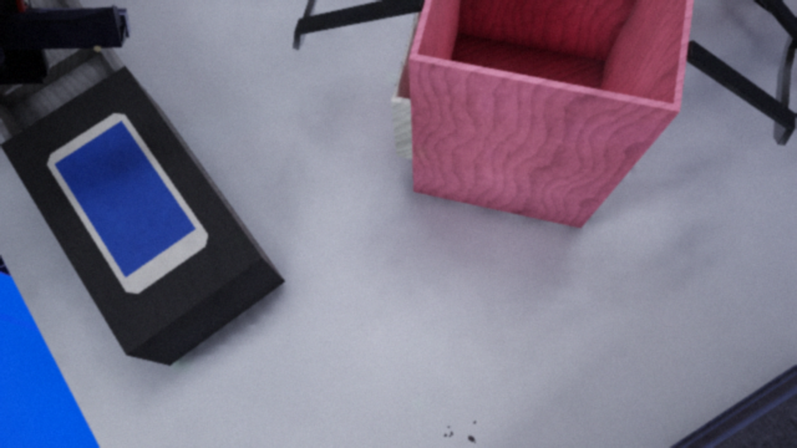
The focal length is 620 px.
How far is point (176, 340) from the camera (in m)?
0.293
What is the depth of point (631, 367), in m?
0.310
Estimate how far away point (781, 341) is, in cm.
31.1
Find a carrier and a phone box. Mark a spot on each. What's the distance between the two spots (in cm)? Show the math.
Carrier: pixel (604, 97), depth ≈ 20.8 cm
Phone box: pixel (102, 142), depth ≈ 30.3 cm
Difference across the image ≈ 21.5 cm
Depth difference = 30.3 − 20.8 = 9.5 cm
Distance = √(difference across the image² + depth difference²) = √(21.5² + 9.5²) = 23.5 cm
